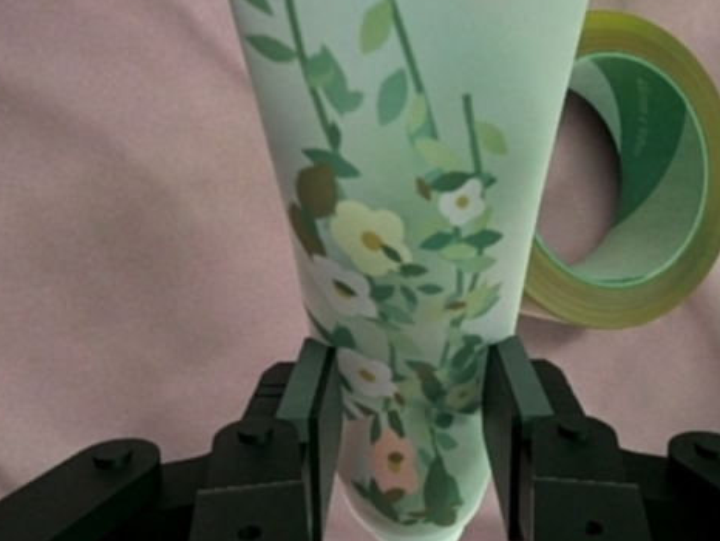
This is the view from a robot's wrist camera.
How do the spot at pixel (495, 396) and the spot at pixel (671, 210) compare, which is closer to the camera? the spot at pixel (495, 396)
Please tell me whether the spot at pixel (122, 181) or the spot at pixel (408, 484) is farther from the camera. the spot at pixel (122, 181)
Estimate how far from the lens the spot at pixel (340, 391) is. 155 mm
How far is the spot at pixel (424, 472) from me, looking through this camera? 161 mm
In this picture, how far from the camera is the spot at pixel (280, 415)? 121 mm
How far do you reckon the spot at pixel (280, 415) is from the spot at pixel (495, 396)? 40 mm
